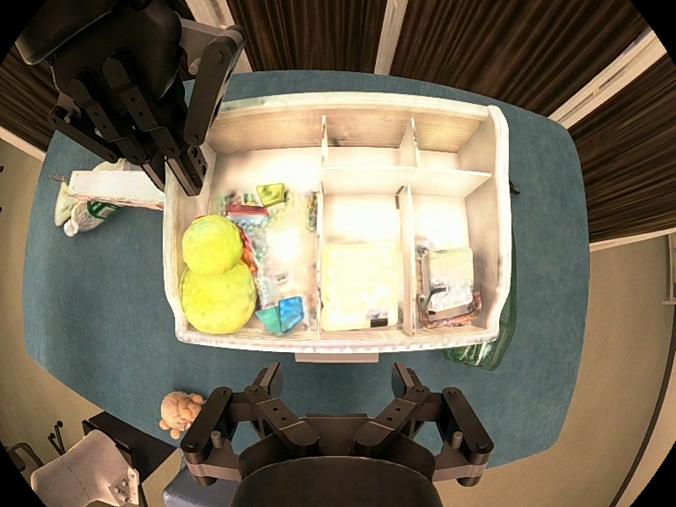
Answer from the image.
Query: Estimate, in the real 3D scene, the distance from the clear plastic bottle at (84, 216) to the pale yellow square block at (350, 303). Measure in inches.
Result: About 20.0 in.
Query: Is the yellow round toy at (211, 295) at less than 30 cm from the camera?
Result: Yes.
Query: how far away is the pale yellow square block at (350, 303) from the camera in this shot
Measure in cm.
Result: That's 15.8 cm.
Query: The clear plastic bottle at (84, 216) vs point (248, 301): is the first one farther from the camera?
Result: Yes.
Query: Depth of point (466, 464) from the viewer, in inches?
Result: The depth is 3.1 in.
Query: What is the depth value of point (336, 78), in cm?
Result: About 40.3 cm.
